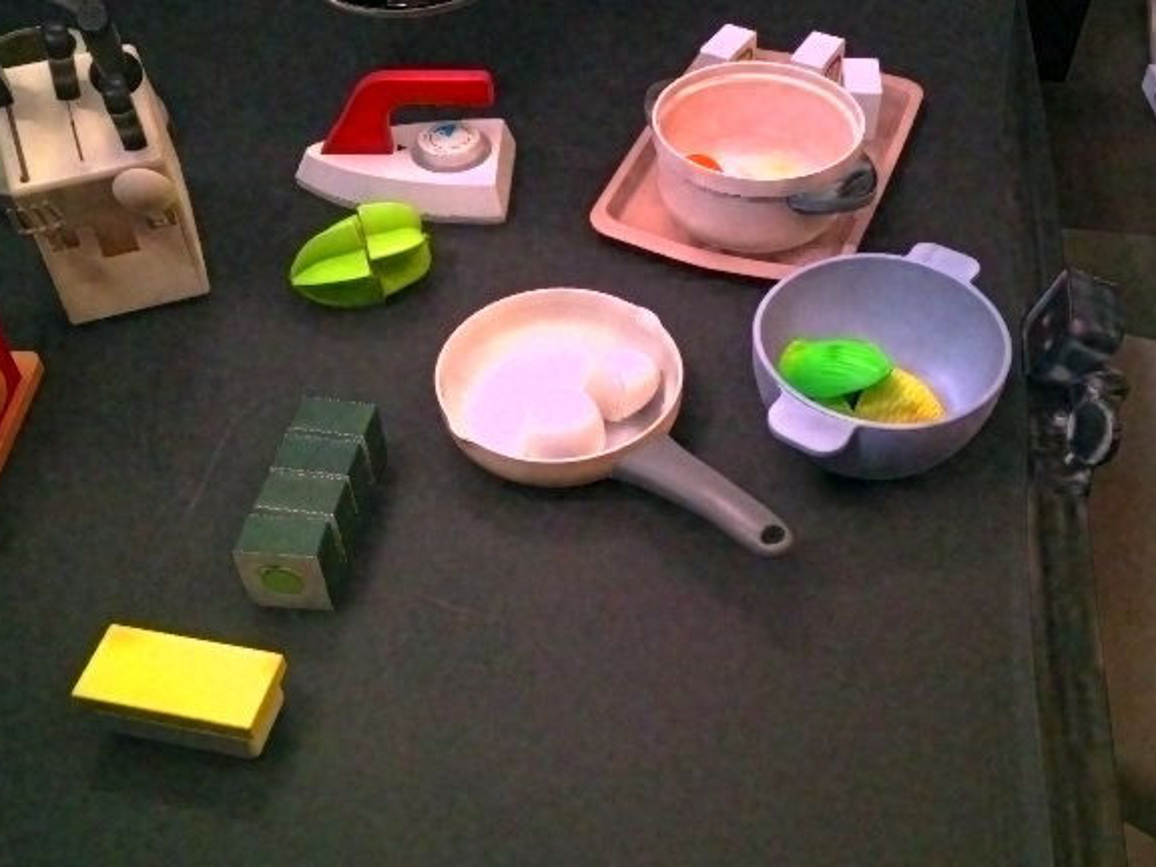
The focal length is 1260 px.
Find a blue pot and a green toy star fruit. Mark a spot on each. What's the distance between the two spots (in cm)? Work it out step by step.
Blue pot: pixel (926, 287), depth ≈ 62.3 cm
Green toy star fruit: pixel (370, 265), depth ≈ 66.4 cm
Gap across the image ≈ 28.3 cm
Depth gap = 66.4 − 62.3 = 4.1 cm
Total distance = √(gap across the image² + depth gap²) = √(28.3² + 4.1²) = 28.6 cm
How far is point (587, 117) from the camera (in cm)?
80.4
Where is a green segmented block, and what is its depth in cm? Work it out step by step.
Pixel: (275, 484)
Edge pixels: (267, 477), (360, 533)
Size in pixels = √((360 − 267)² + (533 − 477)²) = 109 px
Real size ≈ 5.0 cm
Distance = focal length × real size ÷ size in pixels = 1260 × 5.0 ÷ 109 = 57.8 cm
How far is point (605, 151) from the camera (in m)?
0.778
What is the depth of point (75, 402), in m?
0.636
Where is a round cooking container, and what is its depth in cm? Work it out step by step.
Pixel: (793, 205)
Edge pixels: (658, 175), (864, 134)
Size in pixels = √((864 − 658)² + (175 − 134)²) = 210 px
Real size ≈ 11.5 cm
Distance = focal length × real size ÷ size in pixels = 1260 × 11.5 ÷ 210 = 69.0 cm
